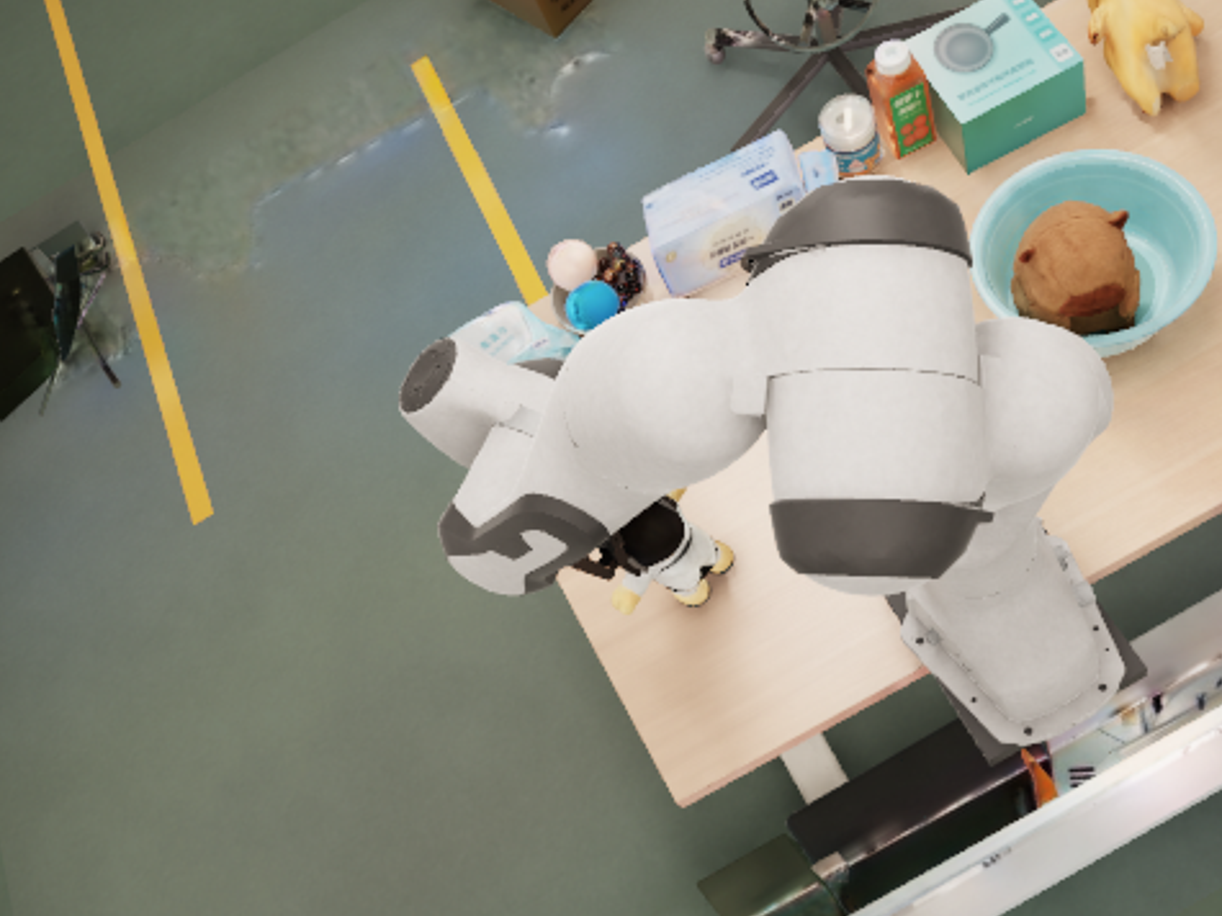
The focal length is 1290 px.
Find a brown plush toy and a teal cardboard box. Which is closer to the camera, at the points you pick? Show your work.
Brown plush toy: at (1084, 284), depth ≈ 123.3 cm
Teal cardboard box: at (991, 65), depth ≈ 146.9 cm
Compare the depths: 123.3 < 146.9
Closer to the camera: brown plush toy
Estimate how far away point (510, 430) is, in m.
0.978
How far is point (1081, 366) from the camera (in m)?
0.699
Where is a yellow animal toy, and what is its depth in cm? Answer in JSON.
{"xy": [1135, 34], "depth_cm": 143.6}
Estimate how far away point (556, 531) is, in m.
0.818
